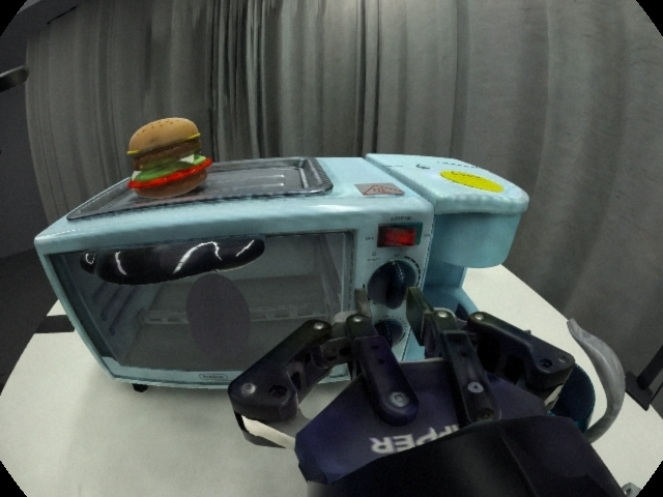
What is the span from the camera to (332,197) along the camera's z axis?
173mm

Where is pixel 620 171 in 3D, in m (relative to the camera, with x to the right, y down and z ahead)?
(0.605, -0.162, 0.318)

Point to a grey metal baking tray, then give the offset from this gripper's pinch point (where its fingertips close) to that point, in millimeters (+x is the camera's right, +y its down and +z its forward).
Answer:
(263,181), offset (-96, -94, 66)

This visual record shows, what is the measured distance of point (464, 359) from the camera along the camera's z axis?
0.265 ft

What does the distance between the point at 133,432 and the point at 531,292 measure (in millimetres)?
619

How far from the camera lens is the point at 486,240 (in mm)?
197

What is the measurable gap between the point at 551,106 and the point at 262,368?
2.579 ft

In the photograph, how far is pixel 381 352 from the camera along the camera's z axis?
0.090 meters

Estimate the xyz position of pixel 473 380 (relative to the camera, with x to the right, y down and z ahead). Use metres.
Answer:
(0.045, 0.042, 0.071)

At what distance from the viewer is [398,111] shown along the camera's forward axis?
1.194m

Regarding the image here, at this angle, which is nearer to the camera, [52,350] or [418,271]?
[418,271]

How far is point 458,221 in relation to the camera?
19.7cm

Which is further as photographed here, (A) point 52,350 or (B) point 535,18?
(B) point 535,18

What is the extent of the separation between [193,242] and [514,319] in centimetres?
42.6

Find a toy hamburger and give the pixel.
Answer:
(167,141)

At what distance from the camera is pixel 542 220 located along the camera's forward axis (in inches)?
21.49

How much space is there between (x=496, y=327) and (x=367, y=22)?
1735 millimetres

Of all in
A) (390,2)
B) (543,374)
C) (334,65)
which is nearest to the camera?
(543,374)

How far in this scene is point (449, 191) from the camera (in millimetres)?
176
